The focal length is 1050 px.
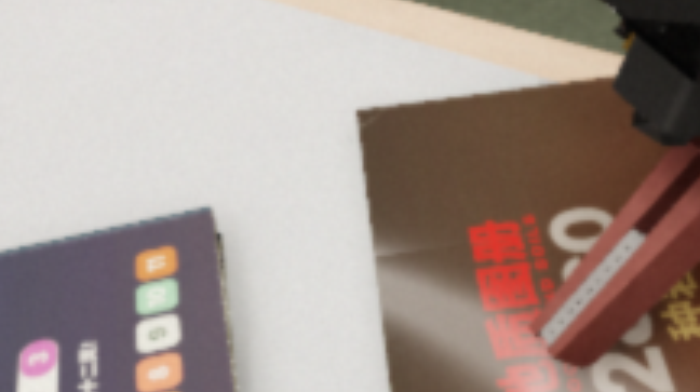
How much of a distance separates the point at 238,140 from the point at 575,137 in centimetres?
12.5

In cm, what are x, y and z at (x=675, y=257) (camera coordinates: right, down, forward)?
(8.9, 1.7, 28.1)

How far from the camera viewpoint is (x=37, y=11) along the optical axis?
478 millimetres

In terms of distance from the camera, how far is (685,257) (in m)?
0.283

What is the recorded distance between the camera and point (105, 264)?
34.4 cm

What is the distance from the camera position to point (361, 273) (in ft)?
1.134

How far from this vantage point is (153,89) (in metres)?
0.428

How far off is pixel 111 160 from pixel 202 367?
12.1cm

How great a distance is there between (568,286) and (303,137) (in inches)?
5.46

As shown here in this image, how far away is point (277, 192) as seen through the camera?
378 mm

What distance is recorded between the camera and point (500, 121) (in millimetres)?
380

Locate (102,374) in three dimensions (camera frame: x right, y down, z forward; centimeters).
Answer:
(-7.0, 5.1, 31.1)

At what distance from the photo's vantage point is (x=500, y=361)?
0.306 metres

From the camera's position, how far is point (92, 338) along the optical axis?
32.2 centimetres

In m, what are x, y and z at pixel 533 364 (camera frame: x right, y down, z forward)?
(0.053, 0.049, 0.304)
